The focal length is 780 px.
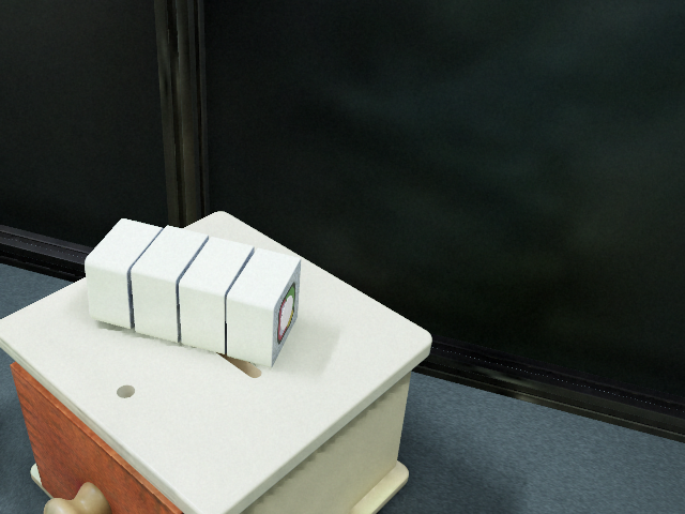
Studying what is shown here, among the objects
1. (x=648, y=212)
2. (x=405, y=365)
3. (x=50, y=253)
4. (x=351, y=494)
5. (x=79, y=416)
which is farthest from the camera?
(x=50, y=253)

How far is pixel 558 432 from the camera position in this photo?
47.3 centimetres

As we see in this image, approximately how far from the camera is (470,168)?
0.441 metres

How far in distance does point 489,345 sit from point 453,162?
0.137m

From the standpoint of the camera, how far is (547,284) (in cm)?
46.9

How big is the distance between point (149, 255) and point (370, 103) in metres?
0.161

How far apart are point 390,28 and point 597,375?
0.845 feet

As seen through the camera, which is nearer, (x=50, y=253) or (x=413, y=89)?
(x=413, y=89)

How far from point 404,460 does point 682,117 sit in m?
0.236

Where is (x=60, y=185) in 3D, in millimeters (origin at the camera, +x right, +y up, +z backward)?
(-194, 49, -537)

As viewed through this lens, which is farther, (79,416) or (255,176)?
(255,176)

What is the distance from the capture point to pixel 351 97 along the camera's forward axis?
43.7cm

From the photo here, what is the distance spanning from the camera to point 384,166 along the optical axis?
456 mm

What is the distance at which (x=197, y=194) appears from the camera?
476 millimetres

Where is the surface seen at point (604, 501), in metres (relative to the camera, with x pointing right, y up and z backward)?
(0.145, -0.136, -0.434)

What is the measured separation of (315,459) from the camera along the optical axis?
34.6 cm

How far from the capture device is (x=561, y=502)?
43.1 cm

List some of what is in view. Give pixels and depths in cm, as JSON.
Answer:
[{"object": "white block", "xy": [131, 238], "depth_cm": 35.3}, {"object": "sushi slice", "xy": [214, 259], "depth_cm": 34.6}]
